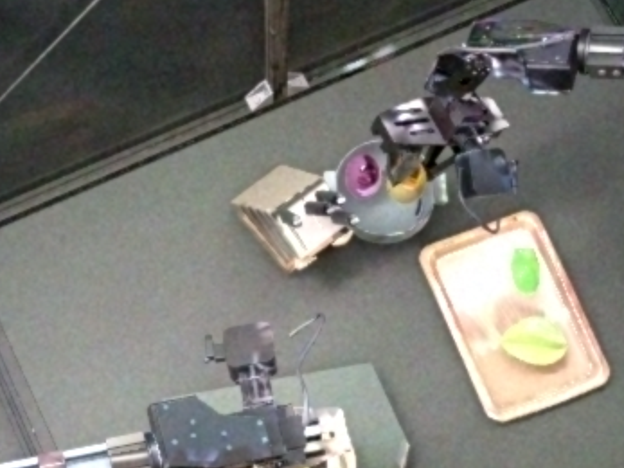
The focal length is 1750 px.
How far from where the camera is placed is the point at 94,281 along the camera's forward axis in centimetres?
202.5

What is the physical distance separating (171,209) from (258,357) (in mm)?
454

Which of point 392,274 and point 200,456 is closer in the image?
point 200,456

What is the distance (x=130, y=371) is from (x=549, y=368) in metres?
0.476

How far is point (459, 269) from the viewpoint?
204.0 cm

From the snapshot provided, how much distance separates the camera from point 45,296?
201.7cm

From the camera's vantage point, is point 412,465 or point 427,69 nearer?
point 412,465

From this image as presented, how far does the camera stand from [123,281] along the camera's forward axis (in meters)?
2.026

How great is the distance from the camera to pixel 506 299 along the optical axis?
202.9cm

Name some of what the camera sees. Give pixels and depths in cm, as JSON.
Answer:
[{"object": "purple egg-shaped toy", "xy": [367, 177], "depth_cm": 200.0}, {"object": "green star fruit", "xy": [529, 344], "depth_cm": 197.6}, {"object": "knife block", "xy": [261, 218], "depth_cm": 196.2}, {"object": "pink tray", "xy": [493, 306], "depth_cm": 202.5}]

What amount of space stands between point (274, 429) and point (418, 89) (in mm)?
690

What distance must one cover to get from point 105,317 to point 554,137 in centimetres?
57.5

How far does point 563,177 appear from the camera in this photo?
2084mm

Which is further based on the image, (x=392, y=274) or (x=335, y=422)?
(x=392, y=274)

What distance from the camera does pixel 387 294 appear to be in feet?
6.658

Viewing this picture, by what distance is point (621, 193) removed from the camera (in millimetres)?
2079

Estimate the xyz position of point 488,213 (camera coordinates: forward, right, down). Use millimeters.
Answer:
(2066, 206, -24)

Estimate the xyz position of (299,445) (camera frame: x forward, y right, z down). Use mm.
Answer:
(1588, -12, 191)
